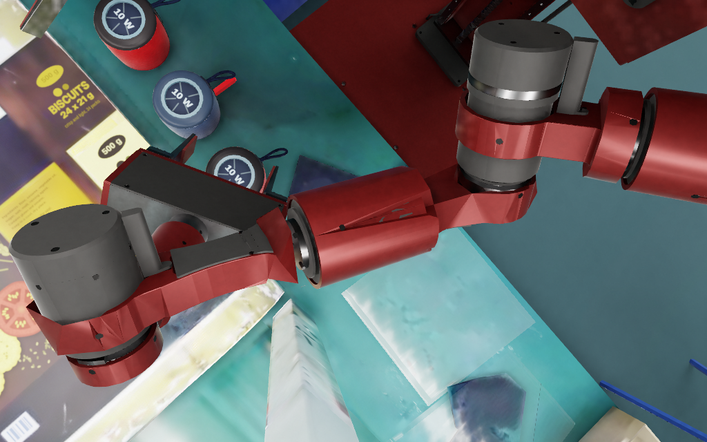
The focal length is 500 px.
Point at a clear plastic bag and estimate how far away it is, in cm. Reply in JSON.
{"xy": [449, 320], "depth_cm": 75.9}
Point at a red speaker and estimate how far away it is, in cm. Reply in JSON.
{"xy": [119, 32], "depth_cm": 61.2}
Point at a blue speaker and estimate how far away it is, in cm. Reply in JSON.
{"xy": [186, 103], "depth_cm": 62.2}
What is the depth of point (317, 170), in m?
0.73
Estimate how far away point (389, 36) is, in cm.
119.0
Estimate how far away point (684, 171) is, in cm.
32.0
